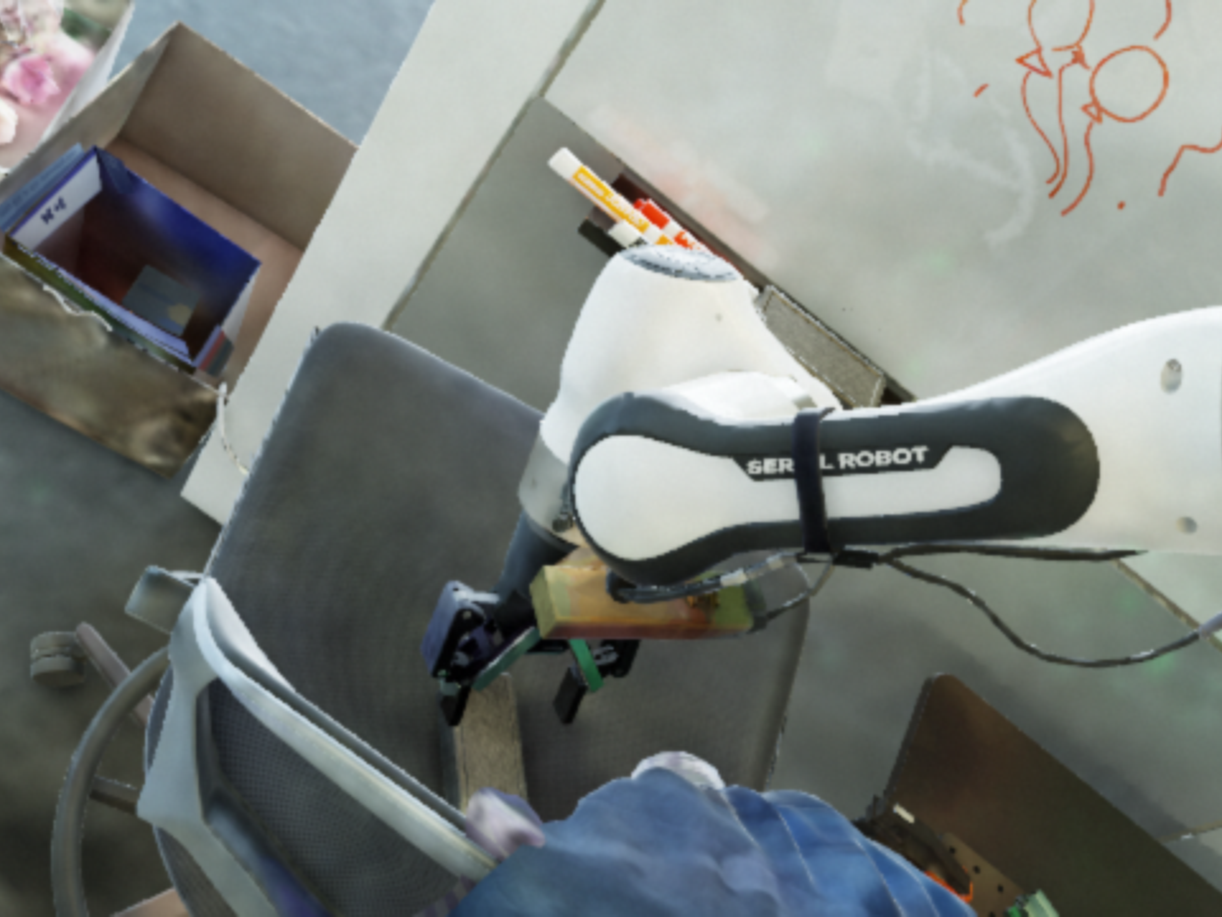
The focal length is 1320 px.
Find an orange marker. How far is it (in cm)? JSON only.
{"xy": [614, 210], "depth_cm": 103.6}
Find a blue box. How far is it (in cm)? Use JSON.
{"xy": [184, 281], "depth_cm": 171.3}
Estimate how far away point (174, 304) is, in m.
1.577
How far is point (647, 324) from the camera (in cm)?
72.6
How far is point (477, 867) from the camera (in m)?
0.480
